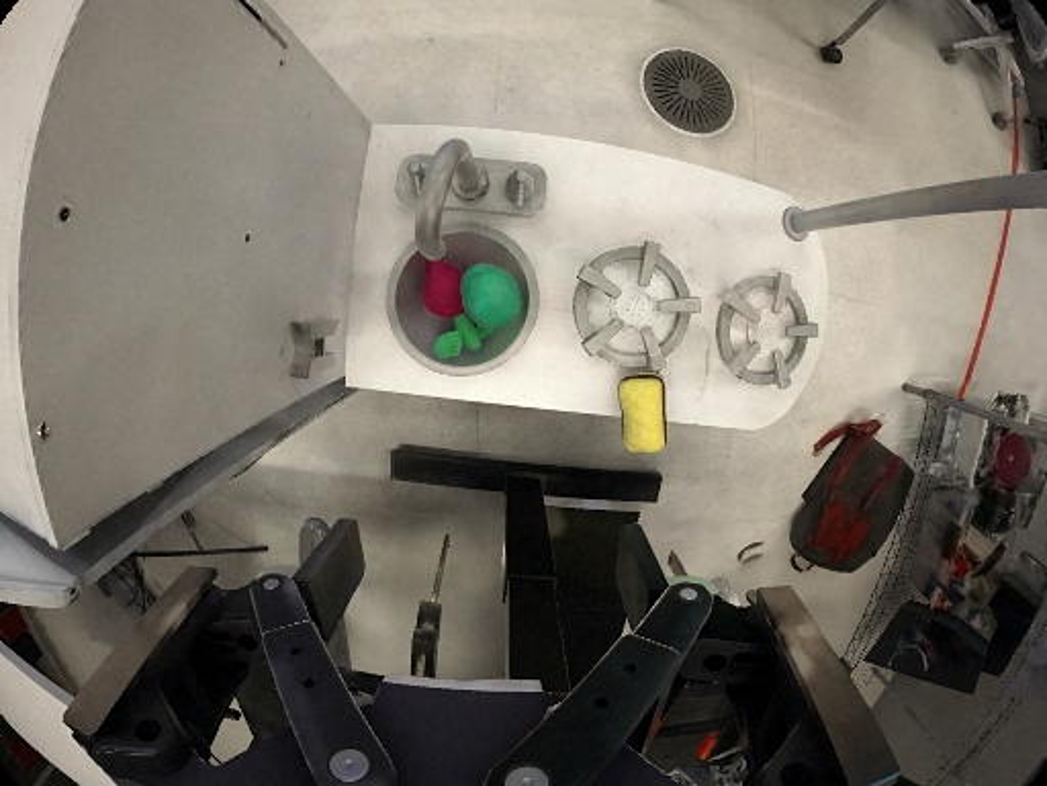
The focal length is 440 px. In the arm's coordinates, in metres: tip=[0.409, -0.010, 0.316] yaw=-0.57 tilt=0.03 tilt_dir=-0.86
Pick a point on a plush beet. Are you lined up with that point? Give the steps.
Plush beet: at (442, 285)
Where the gripper would land: (506, 369)
Error right in the image ≈ -0.068 m
Error up in the image ≈ 0.091 m
Image right, in the arm's axes = (cos(yaw), sin(yaw)) = (cos(-0.57), sin(-0.57)) = (0.842, -0.540)
Image up, in the arm's axes = (-sin(yaw), cos(yaw)) = (0.540, 0.842)
Move = error right × image right + error up × image up = -0.068 × (0.842, -0.540) + 0.091 × (0.540, 0.842) = (-0.008, 0.113) m
New position = tip + move = (0.409, -0.010) + (-0.008, 0.113) = (0.401, 0.103) m
Distance to move = √((-0.008)² + 0.113²) = 0.113 m
Lined up (within 0.02 m)? 0.113 ≥ 0.02, so no
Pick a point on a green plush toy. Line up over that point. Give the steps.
Green plush toy: at (483, 283)
Where the gripper would land: (506, 369)
Error right in the image ≈ -0.022 m
Error up in the image ≈ 0.092 m
Image right, in the arm's axes = (cos(yaw), sin(yaw)) = (cos(-0.57), sin(-0.57)) = (0.842, -0.540)
Image up, in the arm's axes = (-sin(yaw), cos(yaw)) = (0.540, 0.842)
Move = error right × image right + error up × image up = -0.022 × (0.842, -0.540) + 0.092 × (0.540, 0.842) = (0.031, 0.089) m
New position = tip + move = (0.409, -0.010) + (0.031, 0.089) = (0.440, 0.079) m
Distance to move = √(0.031² + 0.089²) = 0.094 m
Lined up before moving (within 0.02 m)? 0.094 ≥ 0.02, so no
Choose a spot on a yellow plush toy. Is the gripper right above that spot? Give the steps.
Yellow plush toy: at (634, 398)
Where the gripper would land: (506, 369)
Error right in the image ≈ 0.131 m
Error up in the image ≈ -0.023 m
Image right, in the arm's axes = (cos(yaw), sin(yaw)) = (cos(-0.57), sin(-0.57)) = (0.842, -0.540)
Image up, in the arm's axes = (-sin(yaw), cos(yaw)) = (0.540, 0.842)
Move = error right × image right + error up × image up = 0.131 × (0.842, -0.540) + (-0.023) × (0.540, 0.842) = (0.098, -0.090) m
New position = tip + move = (0.409, -0.010) + (0.098, -0.090) = (0.507, -0.100) m
Distance to move = √(0.098² + (-0.090)²) = 0.133 m
Lined up (within 0.02 m)? 0.133 ≥ 0.02, so no
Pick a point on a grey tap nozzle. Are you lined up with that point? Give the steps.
Grey tap nozzle: at (440, 183)
Where the gripper would land: (506, 369)
Error right in the image ≈ -0.042 m
Error up in the image ≈ 0.160 m
Image right, in the arm's axes = (cos(yaw), sin(yaw)) = (cos(-0.57), sin(-0.57)) = (0.842, -0.540)
Image up, in the arm's axes = (-sin(yaw), cos(yaw)) = (0.540, 0.842)
Move = error right × image right + error up × image up = -0.042 × (0.842, -0.540) + 0.160 × (0.540, 0.842) = (0.051, 0.157) m
New position = tip + move = (0.409, -0.010) + (0.051, 0.157) = (0.460, 0.147) m
Distance to move = √(0.051² + 0.157²) = 0.165 m
Lined up (within 0.02 m)? 0.165 ≥ 0.02, so no
